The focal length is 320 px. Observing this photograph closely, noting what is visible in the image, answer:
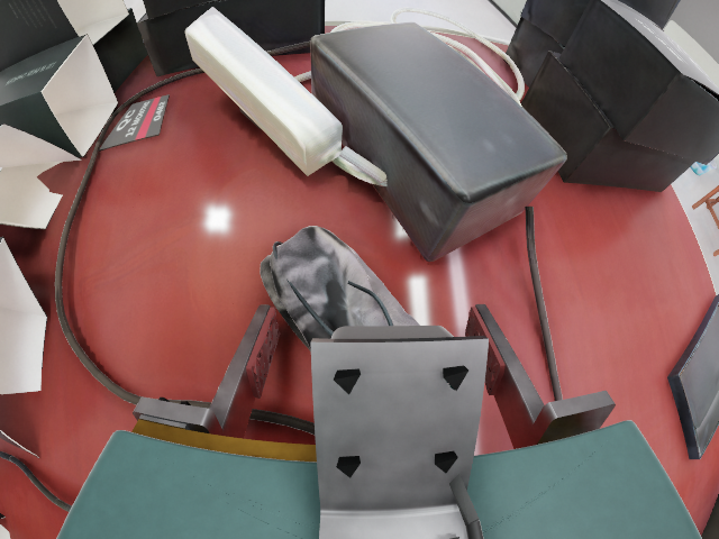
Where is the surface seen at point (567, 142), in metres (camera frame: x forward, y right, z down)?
(0.217, 0.174, -0.106)

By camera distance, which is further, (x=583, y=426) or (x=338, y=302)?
(x=338, y=302)

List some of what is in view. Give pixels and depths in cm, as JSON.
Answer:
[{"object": "white cord", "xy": [520, 81], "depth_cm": 26.2}, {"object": "dark grey cord", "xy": [57, 274], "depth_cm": 15.1}, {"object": "white elongated block", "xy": [275, 99], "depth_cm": 16.5}]

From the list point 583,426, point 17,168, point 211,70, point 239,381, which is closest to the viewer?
point 583,426

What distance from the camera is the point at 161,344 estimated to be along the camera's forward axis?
0.159m

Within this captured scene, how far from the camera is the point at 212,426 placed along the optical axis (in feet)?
0.245

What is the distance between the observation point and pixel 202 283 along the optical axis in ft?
0.576

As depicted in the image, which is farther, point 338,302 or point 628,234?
point 628,234

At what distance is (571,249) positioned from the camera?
207mm

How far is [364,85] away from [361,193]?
72 millimetres

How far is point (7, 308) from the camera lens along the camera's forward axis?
0.146 metres

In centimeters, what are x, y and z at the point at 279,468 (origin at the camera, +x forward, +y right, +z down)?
(5.9, -1.7, 4.3)

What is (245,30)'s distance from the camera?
0.236m

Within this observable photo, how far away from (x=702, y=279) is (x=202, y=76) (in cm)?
57.6

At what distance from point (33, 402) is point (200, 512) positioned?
0.706 feet

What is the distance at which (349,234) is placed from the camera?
19.6cm

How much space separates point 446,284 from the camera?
0.188 m

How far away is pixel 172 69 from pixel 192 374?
302 mm
